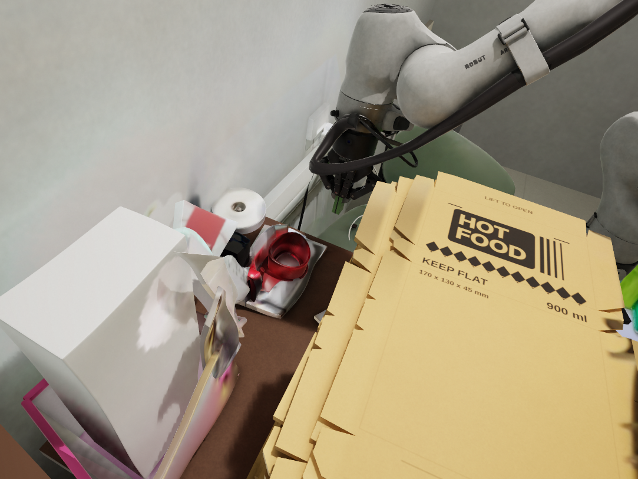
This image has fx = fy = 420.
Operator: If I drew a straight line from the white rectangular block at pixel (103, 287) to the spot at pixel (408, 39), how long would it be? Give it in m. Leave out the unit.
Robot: 0.507
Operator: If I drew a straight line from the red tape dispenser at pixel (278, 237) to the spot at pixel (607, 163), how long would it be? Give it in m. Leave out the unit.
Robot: 0.639
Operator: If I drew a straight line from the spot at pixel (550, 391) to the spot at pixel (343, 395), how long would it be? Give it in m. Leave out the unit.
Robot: 0.160
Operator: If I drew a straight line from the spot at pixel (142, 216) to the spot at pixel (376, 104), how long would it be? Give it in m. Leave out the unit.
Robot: 0.375
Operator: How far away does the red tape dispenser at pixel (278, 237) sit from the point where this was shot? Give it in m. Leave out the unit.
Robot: 0.850
